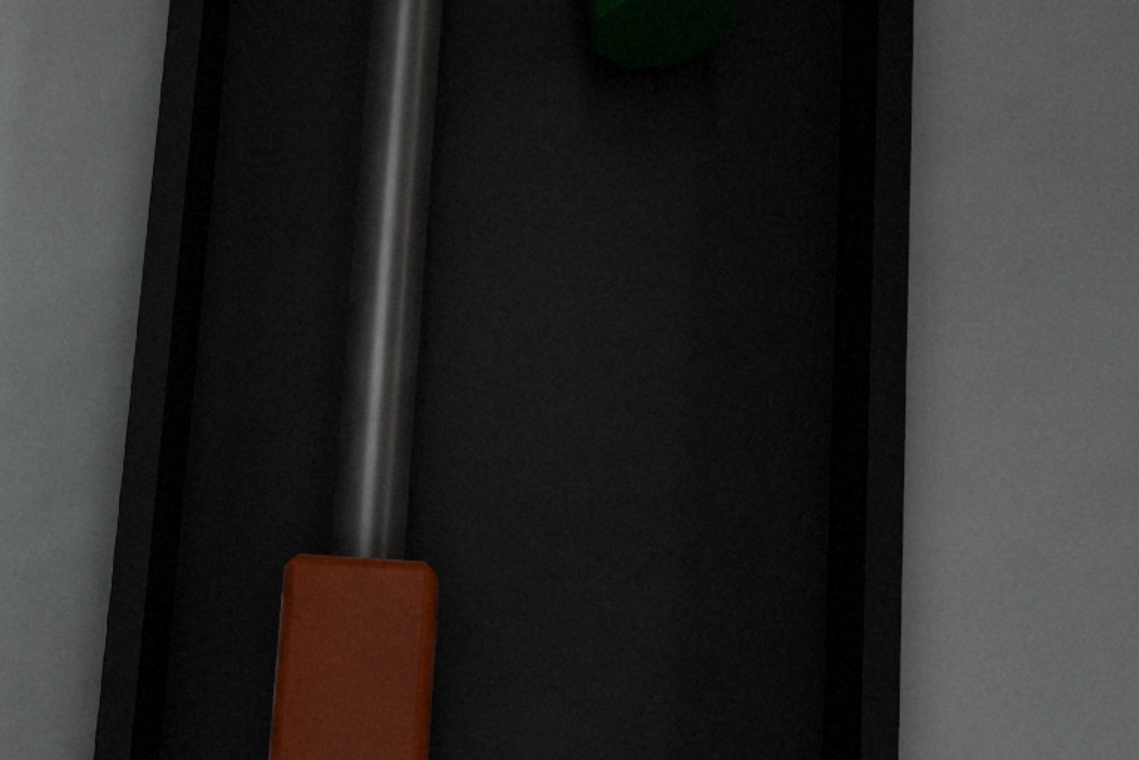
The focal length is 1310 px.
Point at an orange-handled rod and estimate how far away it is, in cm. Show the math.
Location: (373, 713)
Edges: (295, 555), (427, 566)
Span in the image = sqrt((427 - 295)^2 + (566 - 555)^2) = 132 px
Actual span: about 1.4 cm
Depth = focal length * actual span / span in the image = 1310 * 1.4 / 132 = 13.9 cm
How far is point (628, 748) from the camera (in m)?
0.150
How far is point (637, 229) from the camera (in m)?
0.159
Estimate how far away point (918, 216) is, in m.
0.162
